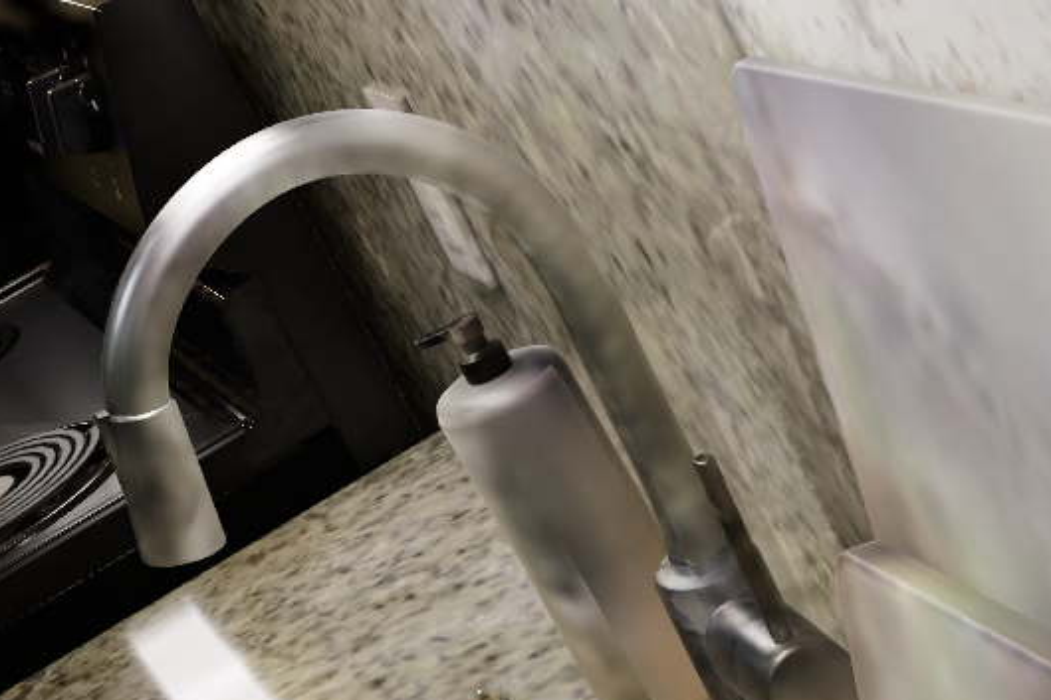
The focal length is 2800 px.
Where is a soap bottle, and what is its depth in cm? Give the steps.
Position in the image: (516, 433)
Endpoints: (513, 550), (634, 481)
Size in pixels = √((634 - 513)² + (550 - 481)²) = 139 px
Physical size ≈ 6.4 cm
Depth = focal length × physical size / size in pixels = 2800 × 6.4 / 139 = 128.9 cm
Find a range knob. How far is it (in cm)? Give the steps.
Position in the image: (72, 116)
Endpoints: (69, 79), (88, 154)
Size in pixels = √((88 - 69)² + (154 - 79)²) = 77 px
Physical size ≈ 4.9 cm
Depth = focal length × physical size / size in pixels = 2800 × 4.9 / 77 = 178.2 cm
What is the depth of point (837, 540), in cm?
120.7
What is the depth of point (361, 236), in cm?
181.1
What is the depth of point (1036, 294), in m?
0.824
